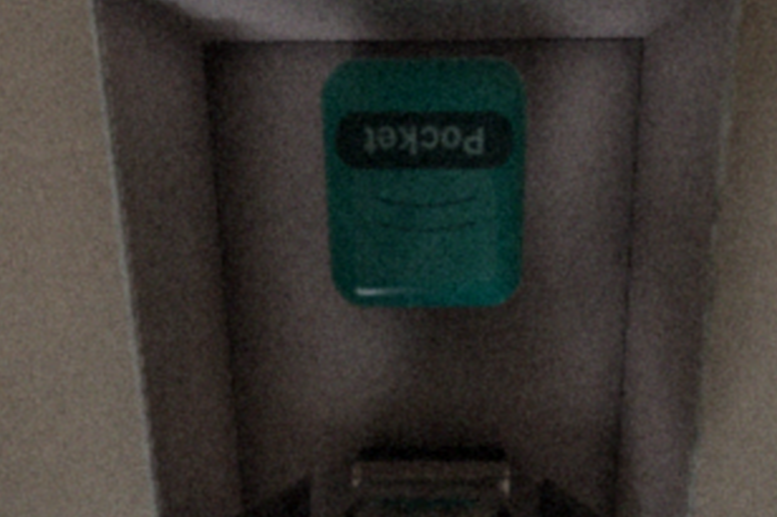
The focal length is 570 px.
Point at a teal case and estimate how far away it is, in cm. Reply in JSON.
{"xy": [399, 167], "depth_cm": 10.9}
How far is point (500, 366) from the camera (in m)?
0.159
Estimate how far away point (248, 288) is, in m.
0.155
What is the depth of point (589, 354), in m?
0.158
